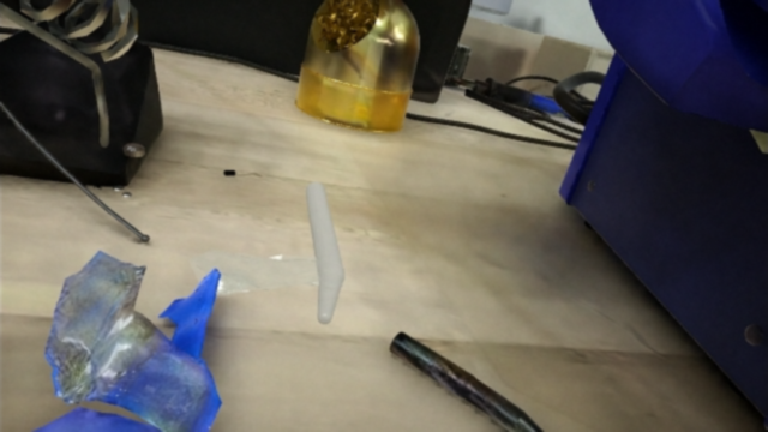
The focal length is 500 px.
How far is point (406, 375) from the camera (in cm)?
10.7
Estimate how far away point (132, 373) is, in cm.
7.4
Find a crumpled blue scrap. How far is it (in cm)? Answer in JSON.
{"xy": [132, 361], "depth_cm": 7.4}
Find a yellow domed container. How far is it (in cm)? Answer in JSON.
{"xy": [346, 77], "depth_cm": 26.7}
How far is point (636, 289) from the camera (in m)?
0.175
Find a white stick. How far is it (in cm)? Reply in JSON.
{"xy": [317, 217], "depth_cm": 15.1}
